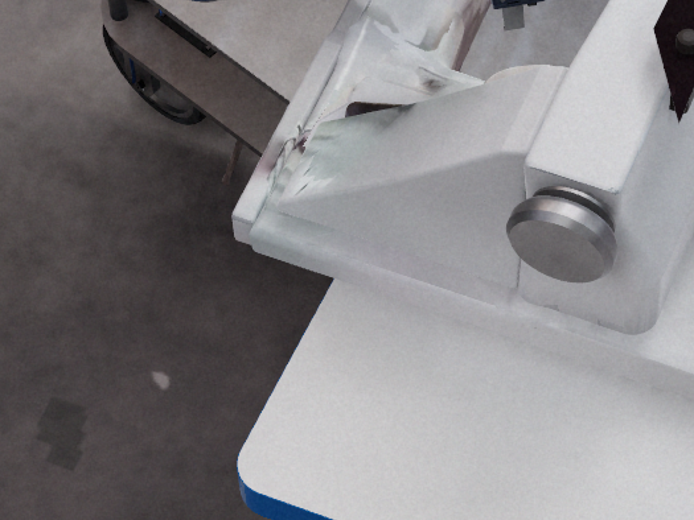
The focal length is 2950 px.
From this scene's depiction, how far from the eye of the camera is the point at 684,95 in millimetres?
2196

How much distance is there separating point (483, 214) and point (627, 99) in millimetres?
159

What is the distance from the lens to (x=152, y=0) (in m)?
3.060

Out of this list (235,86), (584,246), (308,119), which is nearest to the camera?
(584,246)

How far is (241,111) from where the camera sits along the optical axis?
10.341 ft

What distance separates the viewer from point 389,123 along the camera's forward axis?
2.380 metres

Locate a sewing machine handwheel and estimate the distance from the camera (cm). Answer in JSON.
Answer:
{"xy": [553, 228], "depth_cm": 218.3}

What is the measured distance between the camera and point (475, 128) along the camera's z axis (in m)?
2.288

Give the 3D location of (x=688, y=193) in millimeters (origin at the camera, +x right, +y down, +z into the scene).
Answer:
(269, -53, 2325)

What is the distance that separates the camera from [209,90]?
3168 millimetres

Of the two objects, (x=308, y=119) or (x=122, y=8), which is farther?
(x=122, y=8)

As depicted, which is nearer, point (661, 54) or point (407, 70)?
point (661, 54)

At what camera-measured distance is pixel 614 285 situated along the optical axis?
229.7cm

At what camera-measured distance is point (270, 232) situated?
2.428m

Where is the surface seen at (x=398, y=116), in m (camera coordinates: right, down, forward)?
(0.042, -0.116, 2.377)

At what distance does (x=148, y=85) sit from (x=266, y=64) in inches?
15.55

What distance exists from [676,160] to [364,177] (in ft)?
0.816

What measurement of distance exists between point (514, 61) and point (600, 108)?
2.548 feet
